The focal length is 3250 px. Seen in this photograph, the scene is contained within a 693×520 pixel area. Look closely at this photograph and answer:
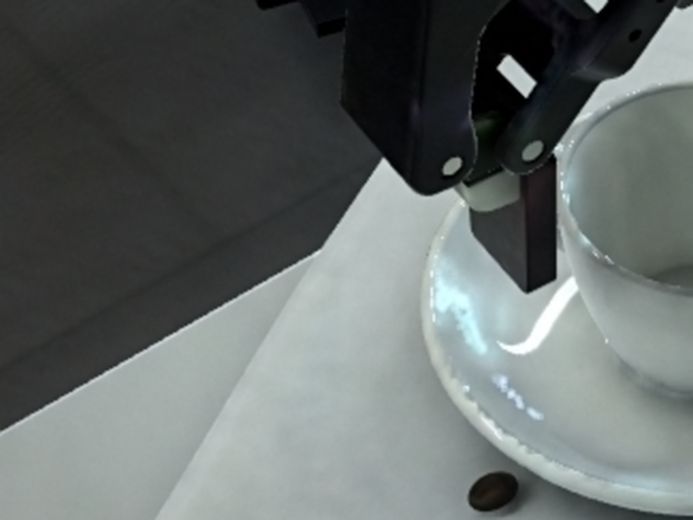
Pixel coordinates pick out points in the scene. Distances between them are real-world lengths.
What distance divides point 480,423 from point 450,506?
0.071 ft

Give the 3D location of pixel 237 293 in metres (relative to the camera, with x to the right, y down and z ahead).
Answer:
(-0.063, 0.019, 1.891)

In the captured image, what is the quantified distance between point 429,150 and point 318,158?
1374mm

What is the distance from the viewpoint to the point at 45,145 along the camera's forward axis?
1980 millimetres

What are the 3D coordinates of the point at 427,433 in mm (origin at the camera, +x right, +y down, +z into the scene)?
(17, 37, 700)

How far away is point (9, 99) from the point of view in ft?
6.589

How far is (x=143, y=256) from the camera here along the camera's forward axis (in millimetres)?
1914

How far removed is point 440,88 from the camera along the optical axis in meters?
0.578

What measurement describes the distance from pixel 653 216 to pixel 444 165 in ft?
0.414

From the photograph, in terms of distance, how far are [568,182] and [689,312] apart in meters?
0.041

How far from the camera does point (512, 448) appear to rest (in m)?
0.672

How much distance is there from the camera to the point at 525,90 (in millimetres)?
770

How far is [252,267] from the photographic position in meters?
1.904

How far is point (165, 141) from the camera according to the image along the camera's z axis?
197.7 cm

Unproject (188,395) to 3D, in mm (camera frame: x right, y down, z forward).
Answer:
(-35, 30, 714)

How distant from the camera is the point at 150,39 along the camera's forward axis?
2.039 metres
